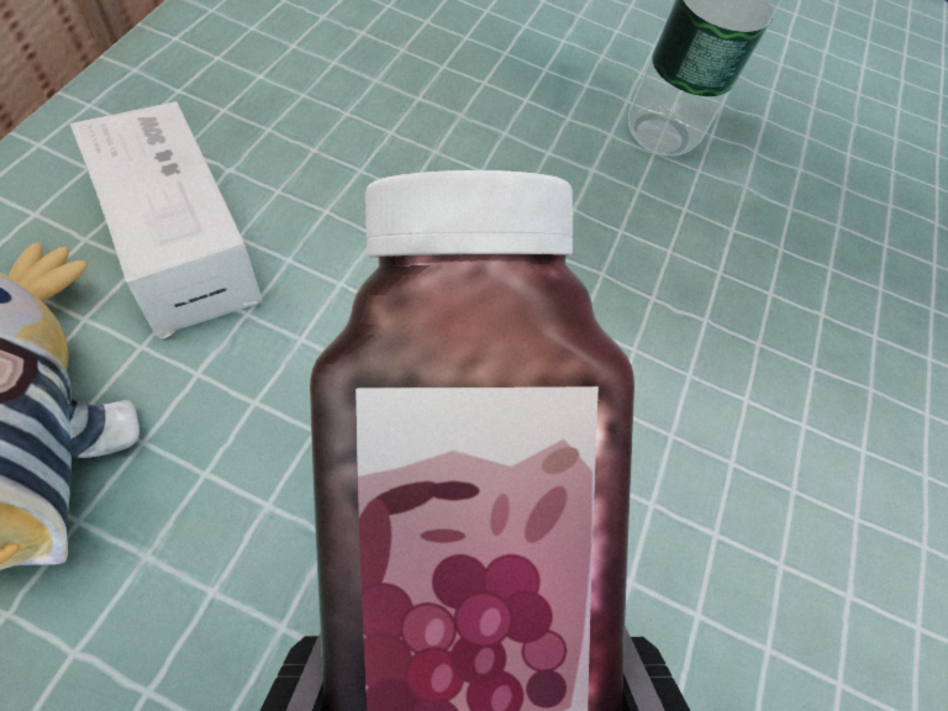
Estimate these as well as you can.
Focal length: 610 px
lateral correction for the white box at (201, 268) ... Left.
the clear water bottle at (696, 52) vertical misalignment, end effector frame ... Up by 0.242 metres.
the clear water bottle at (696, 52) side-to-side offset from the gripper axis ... Right by 0.151 metres.
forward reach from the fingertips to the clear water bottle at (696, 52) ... 0.297 metres.
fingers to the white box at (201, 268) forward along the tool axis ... 0.192 metres.
